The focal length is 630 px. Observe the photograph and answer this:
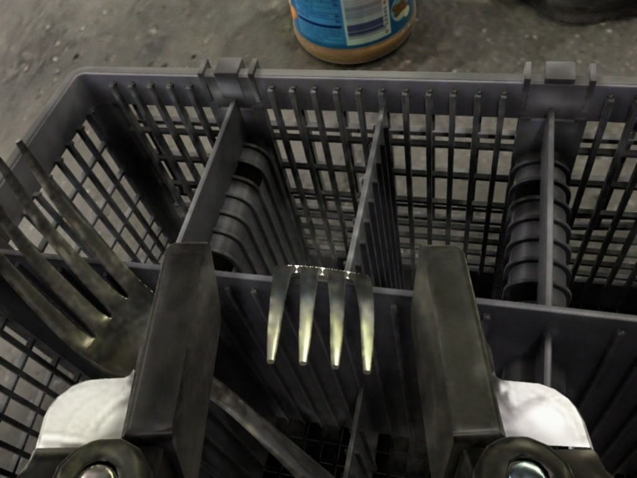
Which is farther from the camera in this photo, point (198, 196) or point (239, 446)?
point (239, 446)

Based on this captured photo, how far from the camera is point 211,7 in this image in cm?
42.7

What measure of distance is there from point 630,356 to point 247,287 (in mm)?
94

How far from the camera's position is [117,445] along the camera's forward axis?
0.077 metres

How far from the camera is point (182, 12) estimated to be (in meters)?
0.429

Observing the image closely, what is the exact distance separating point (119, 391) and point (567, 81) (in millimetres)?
146

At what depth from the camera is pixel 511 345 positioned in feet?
0.512

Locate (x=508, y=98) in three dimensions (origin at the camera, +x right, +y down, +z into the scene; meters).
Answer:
(0.056, -0.041, 0.183)

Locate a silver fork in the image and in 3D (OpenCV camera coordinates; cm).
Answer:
[367, 315], at (0.9, 1.4, 11.6)

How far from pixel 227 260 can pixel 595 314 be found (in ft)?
0.352

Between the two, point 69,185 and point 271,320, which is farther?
point 69,185

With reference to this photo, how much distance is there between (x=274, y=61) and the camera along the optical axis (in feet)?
1.262

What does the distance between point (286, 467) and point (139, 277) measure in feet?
0.211

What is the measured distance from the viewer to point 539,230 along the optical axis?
0.590ft

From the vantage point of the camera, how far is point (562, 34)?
35.7 centimetres

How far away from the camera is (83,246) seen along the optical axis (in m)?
0.226

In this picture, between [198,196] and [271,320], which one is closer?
[271,320]

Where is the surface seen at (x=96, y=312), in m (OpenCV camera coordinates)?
(-0.055, 0.018, 0.155)
